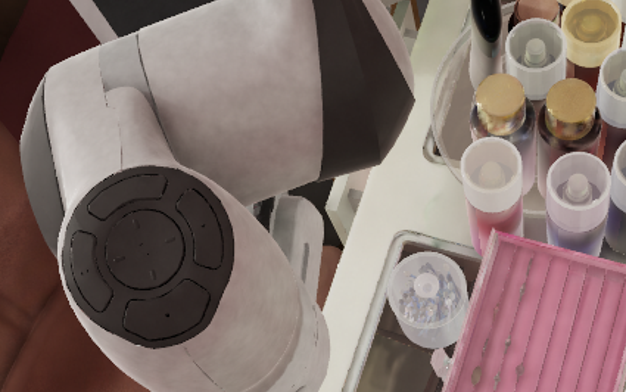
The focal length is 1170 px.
<question>how far away is the pink jewellery box @ (507,370) from the camera in this shot
(in inches)</question>
<answer>37.4 in</answer>
<question>I want to know how far the pink jewellery box @ (507,370) is from pixel (41,109). (in inches)</question>
<answer>21.2 in</answer>
<question>Distance from pixel (209,186) to pixel (212,99) (inches)?</question>
<answer>2.5 in</answer>
<question>What's the as-the-crow-flies distance from pixel (603,156) to pixel (11,127) (inches)?</question>
<answer>52.6 in</answer>
<question>9 in: is pixel (41,109) farther than that from the camera? Yes or no?</question>
<answer>Yes</answer>
